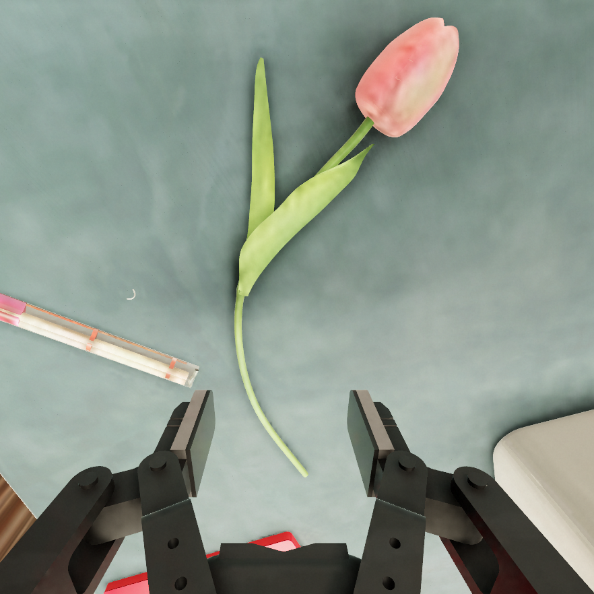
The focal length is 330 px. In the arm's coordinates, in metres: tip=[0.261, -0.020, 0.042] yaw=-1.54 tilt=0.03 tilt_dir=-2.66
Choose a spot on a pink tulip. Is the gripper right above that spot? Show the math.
Pink tulip: at (421, 73)
Going straight down, the gripper lands at: (278, 325)
Gap right in the picture: about 0.060 m
Gap up in the picture: about 0.133 m
Picture right, in the arm's axes = (cos(yaw), sin(yaw)) = (cos(-1.54), sin(-1.54)) = (0.031, -1.000)
Picture up, in the arm's axes = (-sin(yaw), cos(yaw)) = (1.000, 0.031)
Move = gap right * picture right + gap up * picture up = 0.060 * (0.031, -1.000) + 0.133 * (1.000, 0.031) = (0.135, -0.056) m
Goal = tip + move = (0.261, -0.020) + (0.135, -0.056) = (0.396, -0.076) m
Length of the move = sqrt(0.135^2 + (-0.056)^2) = 0.146 m
Lined up (within 0.02 m)? 0.146 >= 0.02, so no
